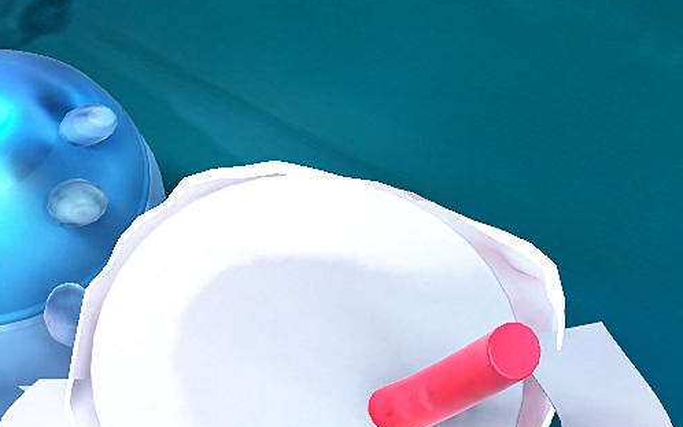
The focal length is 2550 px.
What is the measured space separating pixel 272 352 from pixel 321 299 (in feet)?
0.06

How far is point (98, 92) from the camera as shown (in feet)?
2.08

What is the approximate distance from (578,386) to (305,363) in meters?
0.06

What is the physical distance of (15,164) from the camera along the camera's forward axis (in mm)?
609

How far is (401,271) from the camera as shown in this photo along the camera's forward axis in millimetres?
575

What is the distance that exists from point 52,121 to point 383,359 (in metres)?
0.11

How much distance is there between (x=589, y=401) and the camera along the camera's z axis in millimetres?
564

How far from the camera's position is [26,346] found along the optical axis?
2.094 feet

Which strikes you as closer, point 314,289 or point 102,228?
point 314,289

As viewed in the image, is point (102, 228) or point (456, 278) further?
point (102, 228)

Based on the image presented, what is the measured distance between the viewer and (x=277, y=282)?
574 mm

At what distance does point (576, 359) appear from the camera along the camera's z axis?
1.880 ft

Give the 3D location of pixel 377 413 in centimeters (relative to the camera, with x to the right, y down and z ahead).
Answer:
(0.8, 4.4, 55.6)

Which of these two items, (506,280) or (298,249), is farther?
(506,280)

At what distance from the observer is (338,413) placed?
0.56 metres

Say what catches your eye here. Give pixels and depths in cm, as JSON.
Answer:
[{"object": "white container", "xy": [187, 335], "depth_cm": 56.9}, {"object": "red cylinder", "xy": [520, 352], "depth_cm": 50.3}]

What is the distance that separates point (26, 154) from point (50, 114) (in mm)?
13

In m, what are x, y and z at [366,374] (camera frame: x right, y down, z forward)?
(0.006, 0.036, 0.565)
